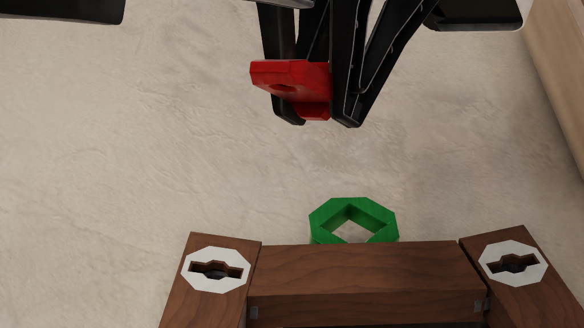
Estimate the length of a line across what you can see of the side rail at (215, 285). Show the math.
True size ≈ 2.6 cm
Edge pixels: (174, 277), (248, 292)
Size in the image = √((248 - 174)² + (292 - 277)²) = 76 px
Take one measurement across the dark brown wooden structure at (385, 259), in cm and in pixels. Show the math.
True size ≈ 7.5 cm
Edge pixels: (256, 264), (467, 257)
Size in the image = √((467 - 256)² + (264 - 257)²) = 211 px
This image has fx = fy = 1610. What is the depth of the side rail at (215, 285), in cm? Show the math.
Depth = focal length · true size / size in the image = 1610 · 2.6 / 76 = 55.1 cm
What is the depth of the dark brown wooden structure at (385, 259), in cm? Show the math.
Depth = focal length · true size / size in the image = 1610 · 7.5 / 211 = 57.2 cm
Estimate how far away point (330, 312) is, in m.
0.559
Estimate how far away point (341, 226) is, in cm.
61.7
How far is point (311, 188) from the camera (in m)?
0.634
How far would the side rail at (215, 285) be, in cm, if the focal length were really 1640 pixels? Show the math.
Depth = focal length · true size / size in the image = 1640 · 2.6 / 76 = 56.1 cm
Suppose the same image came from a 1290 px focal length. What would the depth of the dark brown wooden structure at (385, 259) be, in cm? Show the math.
Depth = focal length · true size / size in the image = 1290 · 7.5 / 211 = 45.9 cm
